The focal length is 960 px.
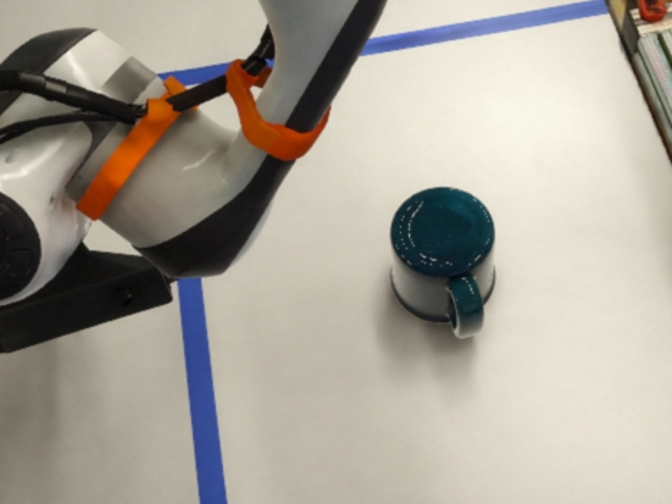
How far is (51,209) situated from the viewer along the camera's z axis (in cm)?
57.1

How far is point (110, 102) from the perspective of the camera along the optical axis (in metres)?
0.566

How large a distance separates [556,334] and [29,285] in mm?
511

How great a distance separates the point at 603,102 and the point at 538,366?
319mm

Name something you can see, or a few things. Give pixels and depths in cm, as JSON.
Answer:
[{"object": "dark teal mug", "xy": [455, 221], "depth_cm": 86.7}]

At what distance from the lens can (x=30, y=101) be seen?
57.5cm

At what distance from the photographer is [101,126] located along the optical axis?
1.906ft

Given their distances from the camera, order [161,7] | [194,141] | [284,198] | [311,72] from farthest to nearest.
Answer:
[161,7]
[284,198]
[194,141]
[311,72]

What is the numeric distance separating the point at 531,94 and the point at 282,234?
1.030ft

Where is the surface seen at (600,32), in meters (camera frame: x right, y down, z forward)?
(0.300, -0.250, 1.072)

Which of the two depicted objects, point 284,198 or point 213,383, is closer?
point 213,383

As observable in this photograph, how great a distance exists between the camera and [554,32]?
1078 mm

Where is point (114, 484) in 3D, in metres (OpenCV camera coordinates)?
(-0.197, 0.207, 0.876)

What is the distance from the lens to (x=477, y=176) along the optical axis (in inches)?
39.17

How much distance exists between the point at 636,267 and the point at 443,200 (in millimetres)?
212

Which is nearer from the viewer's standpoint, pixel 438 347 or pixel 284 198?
pixel 438 347

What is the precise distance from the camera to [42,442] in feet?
2.961

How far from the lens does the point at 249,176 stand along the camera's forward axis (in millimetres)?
581
